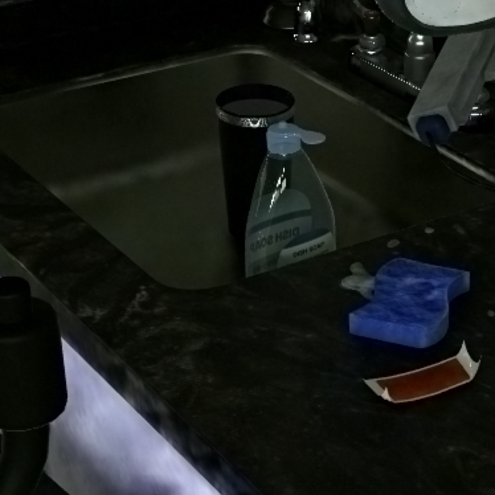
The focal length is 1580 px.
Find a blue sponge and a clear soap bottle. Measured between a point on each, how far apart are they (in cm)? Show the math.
Blue sponge: at (403, 313), depth ≈ 132.0 cm
Clear soap bottle: at (294, 195), depth ≈ 148.4 cm
Offset in the image plane ≈ 15.1 cm
Depth offset = 148.4 − 132.0 = 16.4 cm
Distance = √(offset in the image plane² + depth offset²) = √(15.1² + 16.4²) = 22.3 cm
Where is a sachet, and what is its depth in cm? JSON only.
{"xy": [405, 389], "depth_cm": 124.3}
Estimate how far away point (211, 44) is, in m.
1.936
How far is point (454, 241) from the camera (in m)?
1.481
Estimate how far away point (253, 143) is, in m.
1.724
